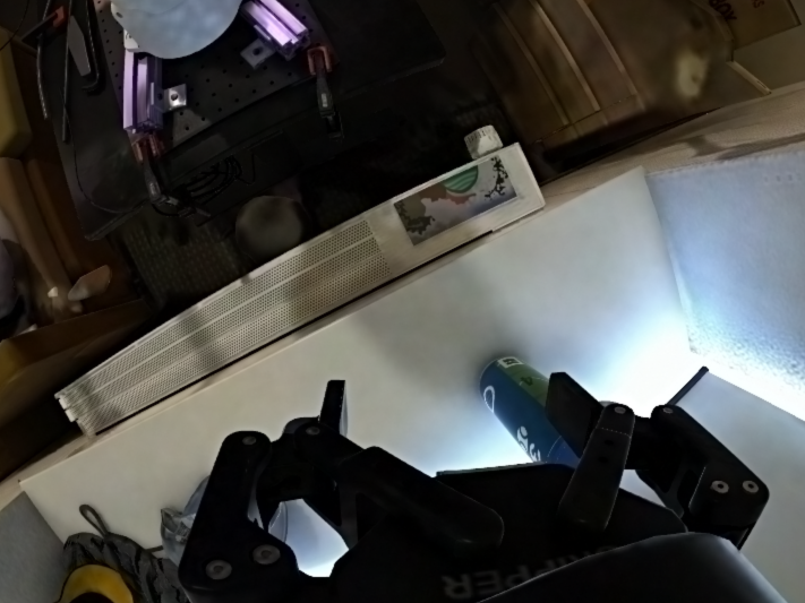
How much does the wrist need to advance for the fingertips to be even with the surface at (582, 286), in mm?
301 mm forward.
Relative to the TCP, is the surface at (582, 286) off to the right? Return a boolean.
true
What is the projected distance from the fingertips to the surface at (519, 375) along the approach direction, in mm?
About 211 mm, forward only.
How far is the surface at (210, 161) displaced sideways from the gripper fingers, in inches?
Looks like 9.8 in left.
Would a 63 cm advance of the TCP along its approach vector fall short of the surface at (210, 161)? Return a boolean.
false
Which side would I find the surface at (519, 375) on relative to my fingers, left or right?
Right, as far as I can tell.
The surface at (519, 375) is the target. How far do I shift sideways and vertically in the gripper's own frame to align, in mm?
It's 125 mm right and 93 mm down.
